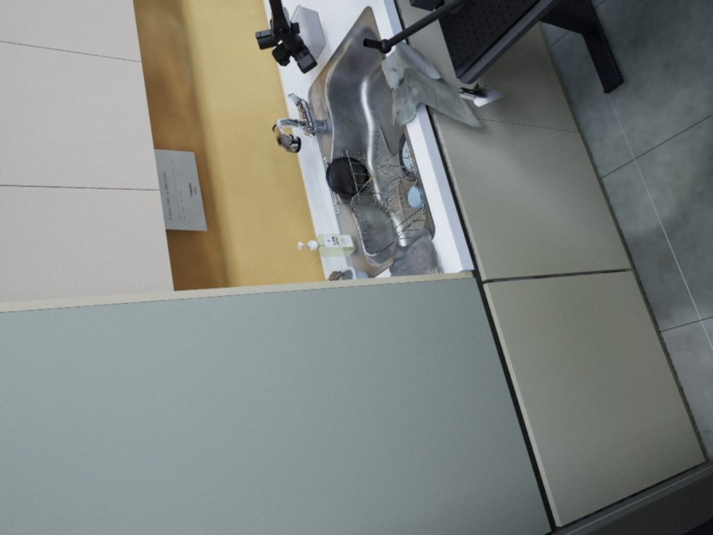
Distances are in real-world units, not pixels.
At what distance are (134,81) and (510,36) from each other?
1.044 metres

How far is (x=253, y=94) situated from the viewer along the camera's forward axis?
2162 mm

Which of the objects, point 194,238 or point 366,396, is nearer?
point 366,396

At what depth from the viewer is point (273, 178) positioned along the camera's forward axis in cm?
207.0

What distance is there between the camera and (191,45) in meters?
2.099

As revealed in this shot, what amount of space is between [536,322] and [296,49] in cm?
119.2

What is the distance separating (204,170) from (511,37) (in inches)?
42.42

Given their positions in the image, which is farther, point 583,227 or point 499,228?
point 583,227

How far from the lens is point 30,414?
3.001ft

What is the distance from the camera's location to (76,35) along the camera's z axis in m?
1.535

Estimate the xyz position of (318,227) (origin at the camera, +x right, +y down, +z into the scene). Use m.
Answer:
(-0.141, -0.149, 2.071)

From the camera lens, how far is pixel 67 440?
0.927 m

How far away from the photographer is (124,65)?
1575 millimetres

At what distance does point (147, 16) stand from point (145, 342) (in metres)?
1.508

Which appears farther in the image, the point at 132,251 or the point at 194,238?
the point at 194,238

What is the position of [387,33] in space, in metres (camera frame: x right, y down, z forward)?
(0.097, -0.733, 1.747)

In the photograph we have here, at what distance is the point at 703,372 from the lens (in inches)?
71.35
